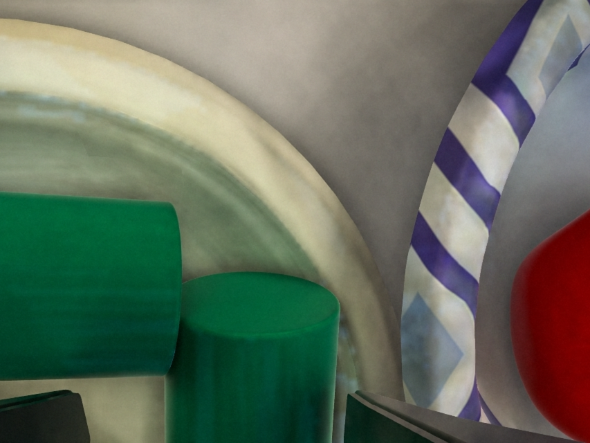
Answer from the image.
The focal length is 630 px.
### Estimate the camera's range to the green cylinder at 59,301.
3.4 inches

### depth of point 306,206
4.4 inches

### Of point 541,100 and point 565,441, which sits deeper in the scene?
point 541,100

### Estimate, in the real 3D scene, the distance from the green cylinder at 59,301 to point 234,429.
1.3 inches

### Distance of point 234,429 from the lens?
3.7 inches

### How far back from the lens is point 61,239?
3.5 inches

